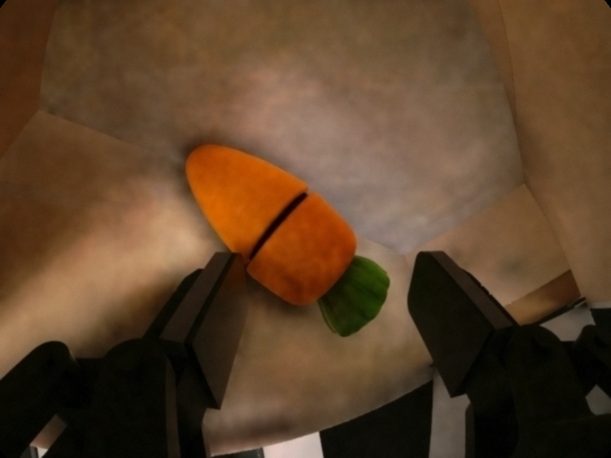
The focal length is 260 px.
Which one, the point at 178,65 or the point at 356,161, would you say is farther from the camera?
the point at 356,161

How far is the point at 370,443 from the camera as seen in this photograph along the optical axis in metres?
1.013

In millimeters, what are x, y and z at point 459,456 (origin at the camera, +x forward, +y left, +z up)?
(95, -94, -140)

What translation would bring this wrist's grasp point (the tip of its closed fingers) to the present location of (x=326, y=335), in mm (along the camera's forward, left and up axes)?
(39, -2, -31)

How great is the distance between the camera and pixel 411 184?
13.8cm

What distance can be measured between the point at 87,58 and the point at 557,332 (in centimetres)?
26.8

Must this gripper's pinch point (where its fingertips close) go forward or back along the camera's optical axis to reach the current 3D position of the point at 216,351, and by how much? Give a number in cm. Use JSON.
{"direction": "back", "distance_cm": 2.4}

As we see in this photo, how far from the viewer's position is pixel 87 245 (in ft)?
0.193

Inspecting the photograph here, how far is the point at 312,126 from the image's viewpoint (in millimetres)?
97

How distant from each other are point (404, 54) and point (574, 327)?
18.3cm

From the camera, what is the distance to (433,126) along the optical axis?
0.338 ft

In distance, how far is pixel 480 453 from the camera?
1.08 inches

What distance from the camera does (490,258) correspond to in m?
0.164

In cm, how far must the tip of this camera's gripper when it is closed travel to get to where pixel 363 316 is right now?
1.8

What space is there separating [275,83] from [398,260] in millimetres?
173

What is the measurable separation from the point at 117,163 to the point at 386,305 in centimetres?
16.5

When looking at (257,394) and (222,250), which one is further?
(222,250)

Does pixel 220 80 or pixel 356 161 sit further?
pixel 356 161

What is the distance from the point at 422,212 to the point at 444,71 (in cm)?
10.4

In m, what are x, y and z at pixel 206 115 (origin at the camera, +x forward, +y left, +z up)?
(0.085, 0.036, 0.042)

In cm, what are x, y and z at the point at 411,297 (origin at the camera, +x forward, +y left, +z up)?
(7.4, -3.3, -2.1)

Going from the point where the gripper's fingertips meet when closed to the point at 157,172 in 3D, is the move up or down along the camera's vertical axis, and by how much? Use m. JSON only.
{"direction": "up", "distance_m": 0.039}

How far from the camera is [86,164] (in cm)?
6.8

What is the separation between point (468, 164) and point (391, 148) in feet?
0.190

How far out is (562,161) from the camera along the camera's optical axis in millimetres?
68
